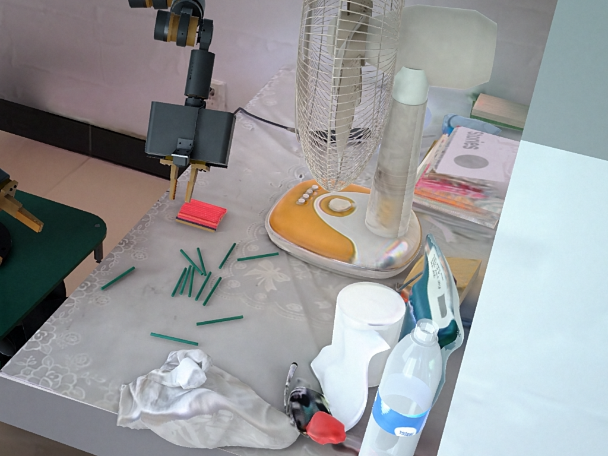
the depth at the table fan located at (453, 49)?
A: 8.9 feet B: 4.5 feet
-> B
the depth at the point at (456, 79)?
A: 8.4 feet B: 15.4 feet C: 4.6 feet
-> C
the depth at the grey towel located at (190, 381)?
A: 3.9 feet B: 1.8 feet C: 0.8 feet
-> A
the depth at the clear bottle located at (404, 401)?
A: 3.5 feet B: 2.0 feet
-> A
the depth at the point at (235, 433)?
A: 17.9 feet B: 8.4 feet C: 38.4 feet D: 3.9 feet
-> D
